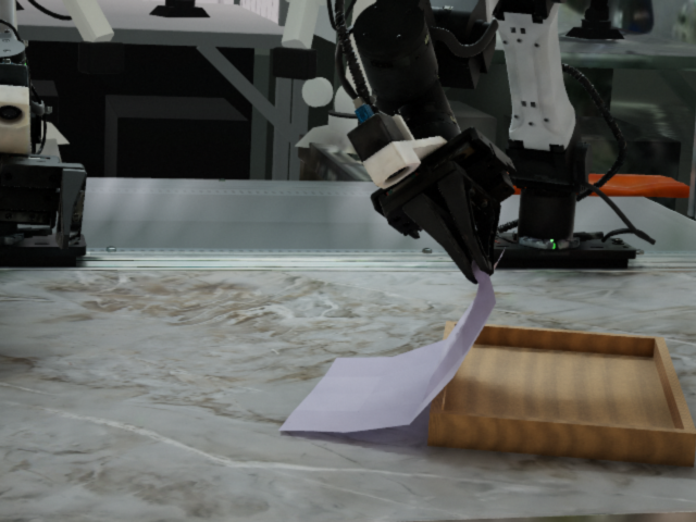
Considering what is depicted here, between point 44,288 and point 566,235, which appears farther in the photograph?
point 566,235

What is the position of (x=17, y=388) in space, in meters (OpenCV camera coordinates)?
(-0.254, 0.098, 1.236)

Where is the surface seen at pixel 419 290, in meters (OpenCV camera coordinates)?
(0.072, 0.030, 1.625)

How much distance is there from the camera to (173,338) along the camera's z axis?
1400 mm

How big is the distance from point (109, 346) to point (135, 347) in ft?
0.073

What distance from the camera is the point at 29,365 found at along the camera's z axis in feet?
4.257

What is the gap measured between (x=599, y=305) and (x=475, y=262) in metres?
0.429

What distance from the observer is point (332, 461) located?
1108 mm

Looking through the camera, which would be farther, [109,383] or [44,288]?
[44,288]

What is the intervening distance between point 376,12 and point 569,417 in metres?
0.345

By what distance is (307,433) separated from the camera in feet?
3.822

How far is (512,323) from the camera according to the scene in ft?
4.962

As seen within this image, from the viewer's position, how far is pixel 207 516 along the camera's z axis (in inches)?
39.30

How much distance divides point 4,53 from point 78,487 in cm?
49.5

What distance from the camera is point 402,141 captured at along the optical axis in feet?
3.856

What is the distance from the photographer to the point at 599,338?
1389mm

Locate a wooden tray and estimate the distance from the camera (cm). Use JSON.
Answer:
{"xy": [517, 440], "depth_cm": 114.3}

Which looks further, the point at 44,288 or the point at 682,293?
the point at 682,293
